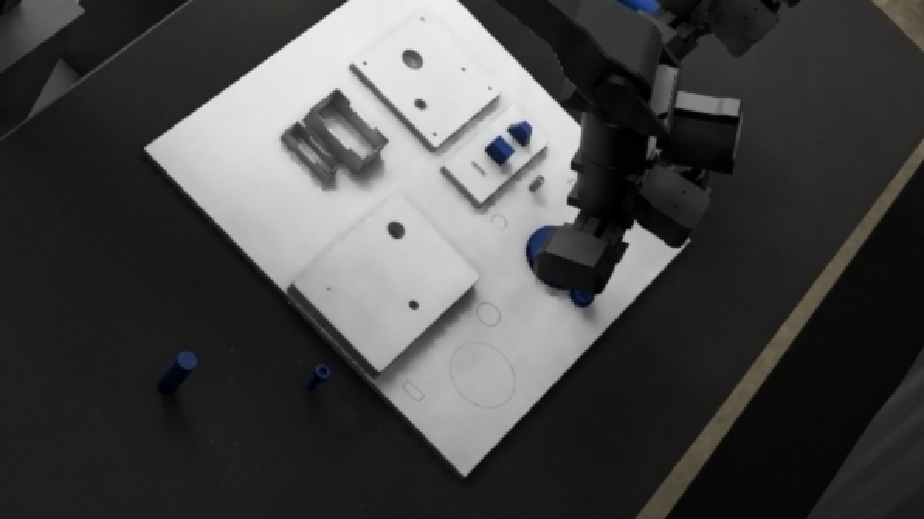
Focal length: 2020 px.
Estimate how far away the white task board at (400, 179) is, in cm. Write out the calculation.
Physical size ≈ 38.3 cm
Opposite edges: (276, 52), (576, 359)
Apparent size = √((576 − 276)² + (359 − 52)²) = 429 px
Depth = focal length × physical size ÷ apparent size = 2020 × 38.3 ÷ 429 = 180.3 cm
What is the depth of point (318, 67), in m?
1.820
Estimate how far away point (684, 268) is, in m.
1.937
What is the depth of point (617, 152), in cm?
165.0
